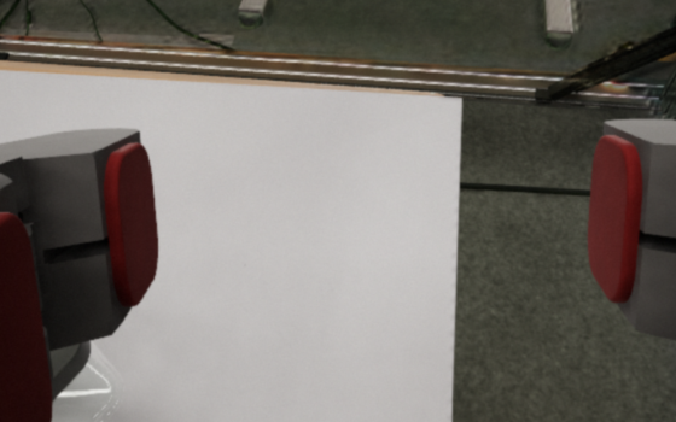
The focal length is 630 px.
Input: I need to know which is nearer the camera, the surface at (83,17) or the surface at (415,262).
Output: the surface at (415,262)
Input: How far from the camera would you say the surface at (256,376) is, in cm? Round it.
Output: 39 centimeters
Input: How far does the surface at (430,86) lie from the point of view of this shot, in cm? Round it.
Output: 141 centimeters
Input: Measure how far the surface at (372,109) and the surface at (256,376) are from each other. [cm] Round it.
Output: 24 centimeters
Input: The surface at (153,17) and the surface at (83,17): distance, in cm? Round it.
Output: 18 centimeters
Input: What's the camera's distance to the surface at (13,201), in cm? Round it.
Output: 8 centimeters
